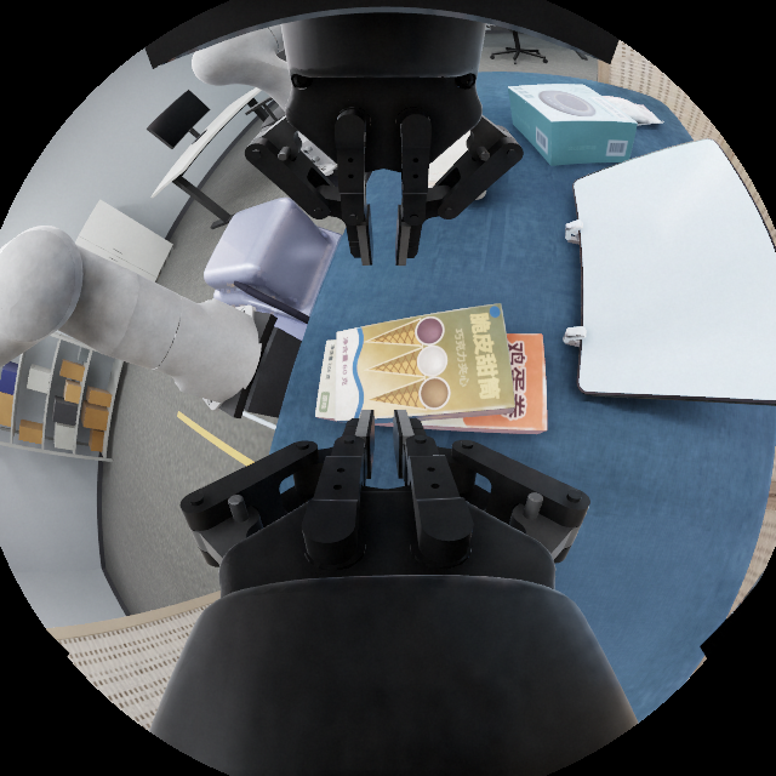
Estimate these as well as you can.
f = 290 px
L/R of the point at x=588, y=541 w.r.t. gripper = right
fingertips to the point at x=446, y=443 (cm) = 16
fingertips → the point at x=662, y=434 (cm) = 30
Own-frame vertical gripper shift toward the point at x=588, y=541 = down
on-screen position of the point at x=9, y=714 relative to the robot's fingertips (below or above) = below
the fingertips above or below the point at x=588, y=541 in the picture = above
